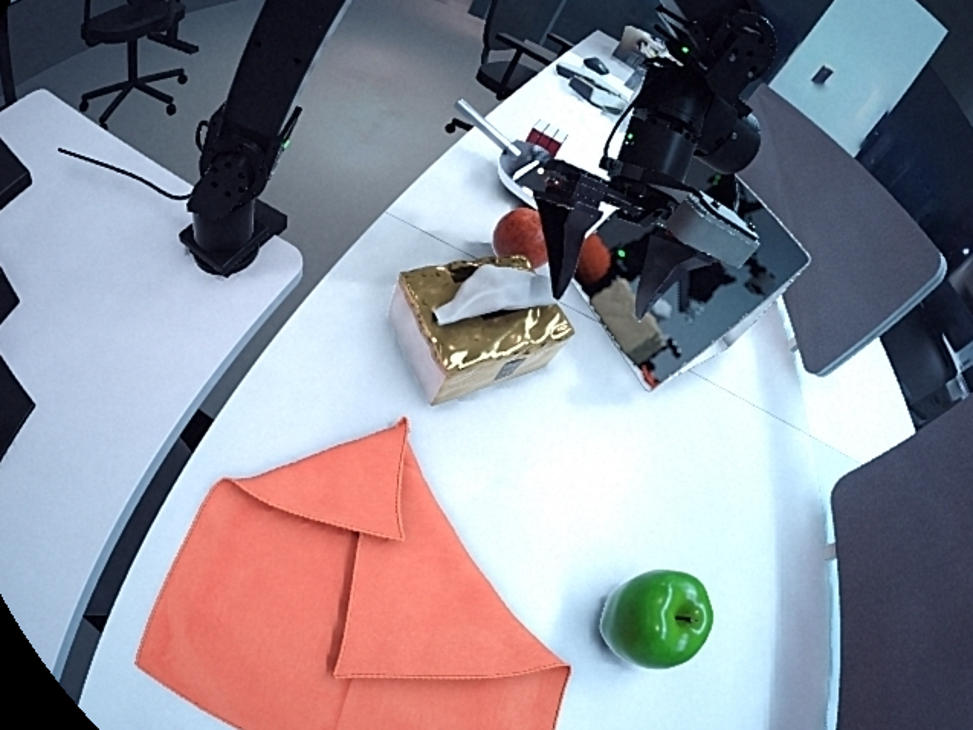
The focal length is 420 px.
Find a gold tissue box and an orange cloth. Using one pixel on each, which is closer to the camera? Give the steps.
Gold tissue box: pixel (451, 306), depth ≈ 31.0 cm
Orange cloth: pixel (365, 553), depth ≈ 22.6 cm
Depths: 22.6 < 31.0
Answer: orange cloth
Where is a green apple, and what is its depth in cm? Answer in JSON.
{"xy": [637, 610], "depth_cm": 22.5}
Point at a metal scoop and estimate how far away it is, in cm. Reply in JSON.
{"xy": [515, 164], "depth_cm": 60.4}
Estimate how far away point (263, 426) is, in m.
0.252
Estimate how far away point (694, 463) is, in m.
0.414
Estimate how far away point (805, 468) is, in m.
0.496
